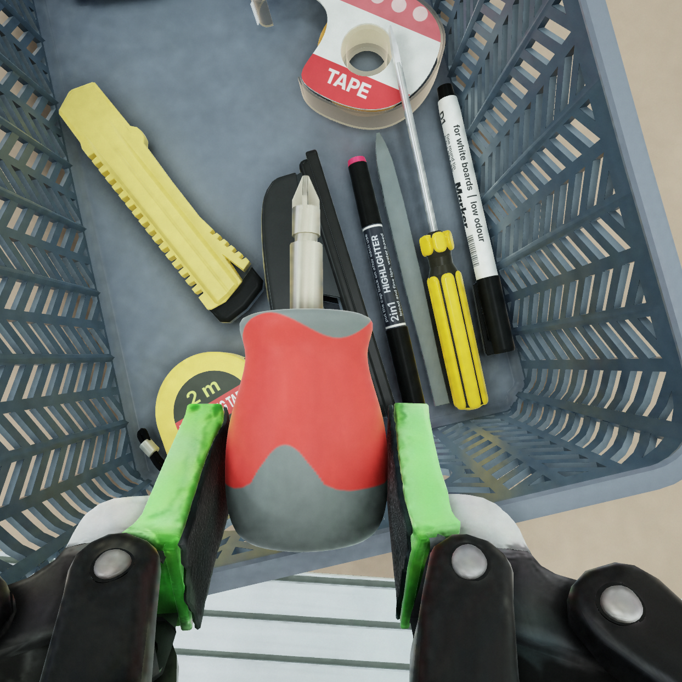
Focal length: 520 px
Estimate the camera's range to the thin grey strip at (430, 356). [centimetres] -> Somewhere near 26.3 centimetres.
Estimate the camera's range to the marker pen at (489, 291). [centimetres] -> Somewhere near 25.4 centimetres.
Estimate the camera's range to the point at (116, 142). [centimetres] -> Somewhere near 25.5 centimetres.
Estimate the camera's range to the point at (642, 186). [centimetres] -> Somewhere near 14.5 centimetres.
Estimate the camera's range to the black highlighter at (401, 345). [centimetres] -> Somewhere near 25.4 centimetres.
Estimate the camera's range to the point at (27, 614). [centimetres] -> Somewhere near 7.1 centimetres.
